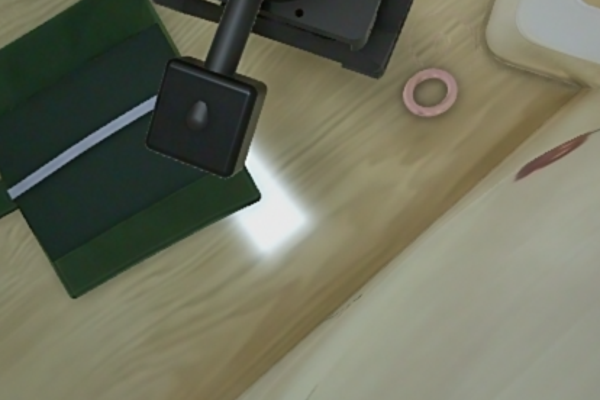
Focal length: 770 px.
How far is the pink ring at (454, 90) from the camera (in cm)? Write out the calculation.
Physical size ≈ 4.6 cm
Edge pixels: (402, 92), (457, 92)
Size in the image = 457 − 402 = 55 px
Distance from the camera = focal length × physical size / size in the image = 770 × 4.6 / 55 = 64.4 cm
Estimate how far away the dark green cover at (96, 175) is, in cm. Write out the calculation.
Physical size ≈ 22.5 cm
Edge pixels: (17, 39), (145, 259)
Size in the image = √((145 − 17)² + (259 − 39)²) = 255 px
Distance from the camera = focal length × physical size / size in the image = 770 × 22.5 / 255 = 67.9 cm
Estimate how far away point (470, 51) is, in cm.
66.1
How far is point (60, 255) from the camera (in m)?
0.67
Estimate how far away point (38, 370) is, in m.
0.67
